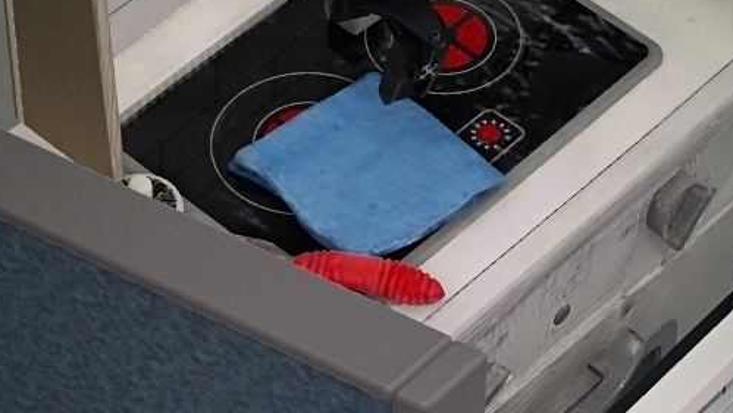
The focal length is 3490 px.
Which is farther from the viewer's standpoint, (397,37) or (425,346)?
(397,37)

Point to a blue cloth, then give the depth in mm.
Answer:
[329, 155], 1950 mm

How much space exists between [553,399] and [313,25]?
260mm

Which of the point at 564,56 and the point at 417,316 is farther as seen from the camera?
the point at 564,56

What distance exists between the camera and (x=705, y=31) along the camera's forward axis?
203.0 cm

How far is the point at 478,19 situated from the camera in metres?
2.029

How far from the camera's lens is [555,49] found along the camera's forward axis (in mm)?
2014

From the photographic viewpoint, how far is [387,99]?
1.863 metres

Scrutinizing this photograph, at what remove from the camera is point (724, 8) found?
6.702 feet

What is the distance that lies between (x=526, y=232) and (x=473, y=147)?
66 millimetres

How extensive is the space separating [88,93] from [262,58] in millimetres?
148

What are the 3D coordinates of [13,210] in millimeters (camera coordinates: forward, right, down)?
(1621, -164, 2)

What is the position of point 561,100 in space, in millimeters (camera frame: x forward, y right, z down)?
(1988, 111, -60)

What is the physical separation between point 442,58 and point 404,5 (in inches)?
1.41

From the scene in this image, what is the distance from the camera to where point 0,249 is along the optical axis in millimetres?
1650

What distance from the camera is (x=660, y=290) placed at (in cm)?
208.3

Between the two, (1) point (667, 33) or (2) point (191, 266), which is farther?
(1) point (667, 33)

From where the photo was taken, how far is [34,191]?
64.11 inches

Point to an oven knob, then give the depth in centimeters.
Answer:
[673,200], 200.3 centimeters
